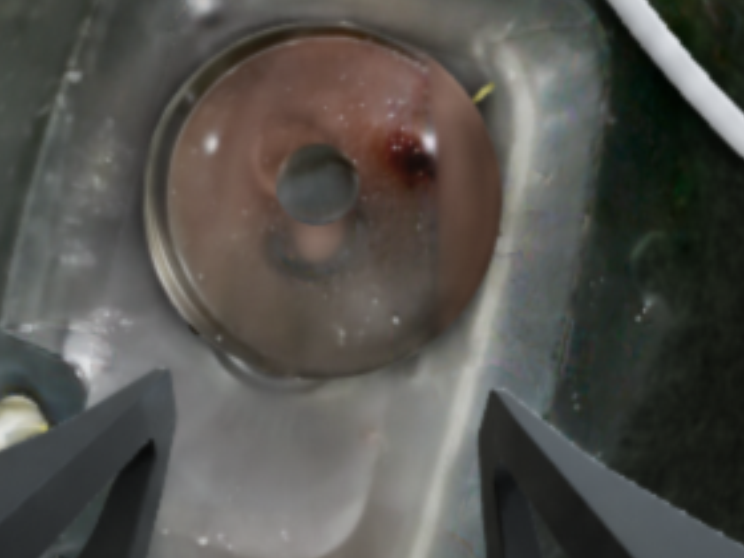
[request] Measured side to side, is the pan lid located at (373,213) larger than 40 centimetres? Answer yes or no.
[reply] no
